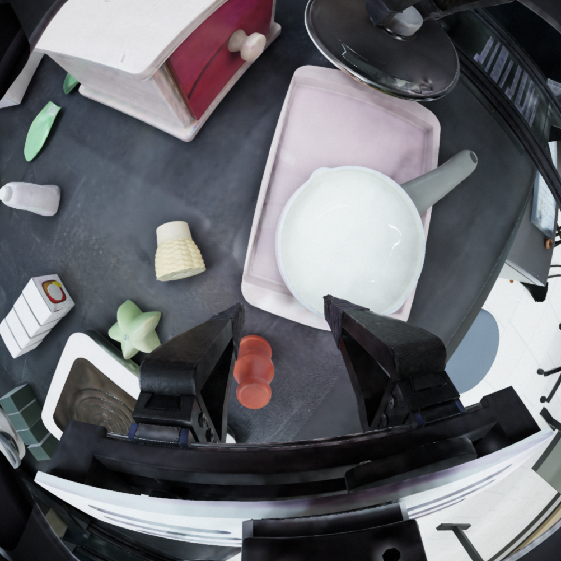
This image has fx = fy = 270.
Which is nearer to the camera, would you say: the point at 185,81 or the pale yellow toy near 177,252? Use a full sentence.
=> Out of the point at 185,81 and the pale yellow toy near 177,252, closest to the camera is the point at 185,81.
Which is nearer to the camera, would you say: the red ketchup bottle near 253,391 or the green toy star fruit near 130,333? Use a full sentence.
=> Out of the red ketchup bottle near 253,391 and the green toy star fruit near 130,333, closest to the camera is the red ketchup bottle.
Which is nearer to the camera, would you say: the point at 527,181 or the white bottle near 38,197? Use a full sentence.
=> Out of the point at 527,181 and the white bottle near 38,197, closest to the camera is the white bottle near 38,197.
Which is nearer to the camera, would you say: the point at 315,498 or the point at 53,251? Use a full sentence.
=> Out of the point at 315,498 and the point at 53,251, closest to the camera is the point at 315,498.
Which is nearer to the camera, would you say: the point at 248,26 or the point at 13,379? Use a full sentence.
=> Out of the point at 248,26 and the point at 13,379, closest to the camera is the point at 248,26.
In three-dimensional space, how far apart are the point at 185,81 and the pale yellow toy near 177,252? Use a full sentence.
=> distance from the point at 185,81 to the pale yellow toy near 177,252 is roughly 4.5 in
